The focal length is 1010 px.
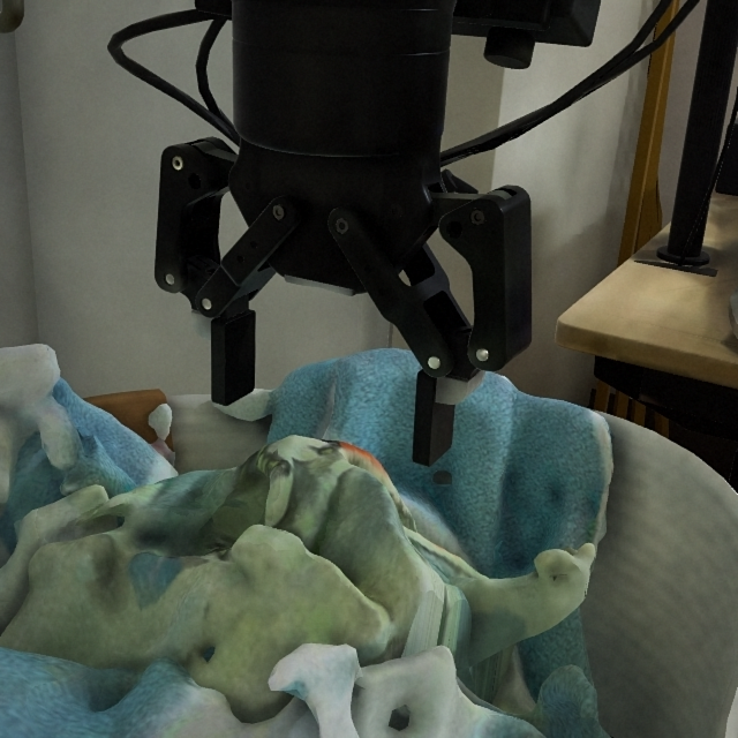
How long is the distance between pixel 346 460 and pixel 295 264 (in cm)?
9.0

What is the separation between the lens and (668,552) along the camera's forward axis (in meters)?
0.476

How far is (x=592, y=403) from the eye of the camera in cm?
225.1

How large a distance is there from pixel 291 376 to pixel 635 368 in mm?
413

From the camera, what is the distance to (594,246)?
198.9cm

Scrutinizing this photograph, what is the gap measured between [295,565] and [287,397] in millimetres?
184

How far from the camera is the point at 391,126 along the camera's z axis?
1.075 ft

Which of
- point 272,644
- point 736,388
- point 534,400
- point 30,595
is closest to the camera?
point 272,644

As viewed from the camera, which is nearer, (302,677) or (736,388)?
(302,677)

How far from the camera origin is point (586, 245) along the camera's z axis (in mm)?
1940

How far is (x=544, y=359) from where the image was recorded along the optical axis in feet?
6.210

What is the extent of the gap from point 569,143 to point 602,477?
131.3cm

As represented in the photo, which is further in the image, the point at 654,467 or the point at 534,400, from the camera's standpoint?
the point at 534,400

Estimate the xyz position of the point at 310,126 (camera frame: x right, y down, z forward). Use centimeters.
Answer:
(-1.9, -7.7, 32.4)

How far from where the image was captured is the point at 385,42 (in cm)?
31.6

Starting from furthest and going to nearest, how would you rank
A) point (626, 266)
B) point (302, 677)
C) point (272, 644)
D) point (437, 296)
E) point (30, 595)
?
point (626, 266) → point (30, 595) → point (437, 296) → point (272, 644) → point (302, 677)

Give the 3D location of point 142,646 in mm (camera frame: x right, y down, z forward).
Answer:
(-85, 104, 382)

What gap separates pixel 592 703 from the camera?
0.374 meters

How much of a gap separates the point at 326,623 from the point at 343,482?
0.215 ft

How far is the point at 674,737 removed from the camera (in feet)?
1.544

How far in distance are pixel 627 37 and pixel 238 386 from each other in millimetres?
1635

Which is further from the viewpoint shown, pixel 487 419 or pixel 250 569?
pixel 487 419

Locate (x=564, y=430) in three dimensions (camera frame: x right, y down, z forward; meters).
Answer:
(0.097, 0.031, 0.504)
